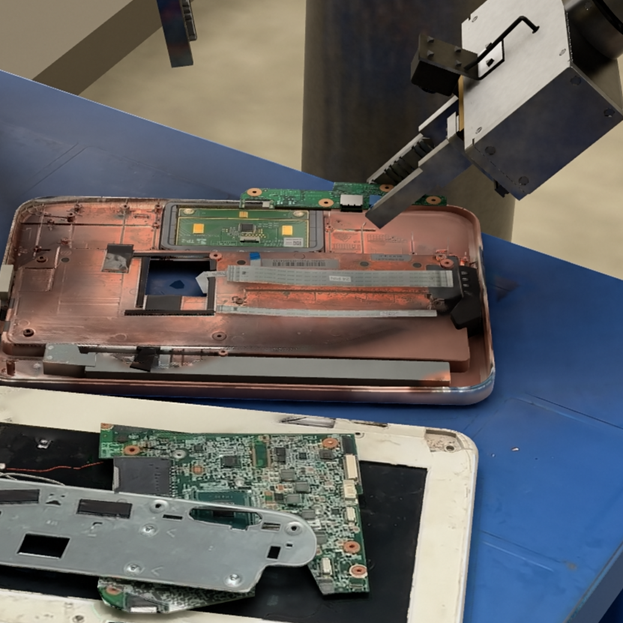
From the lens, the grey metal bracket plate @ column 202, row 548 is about 3 feet away.
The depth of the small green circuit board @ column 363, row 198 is 4 feet.
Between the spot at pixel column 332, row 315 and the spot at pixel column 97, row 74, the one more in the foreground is the spot at pixel column 332, row 315.
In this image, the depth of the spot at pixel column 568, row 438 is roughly 4 feet.
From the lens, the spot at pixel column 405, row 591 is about 3 feet away.
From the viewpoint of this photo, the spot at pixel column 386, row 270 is 4 feet away.
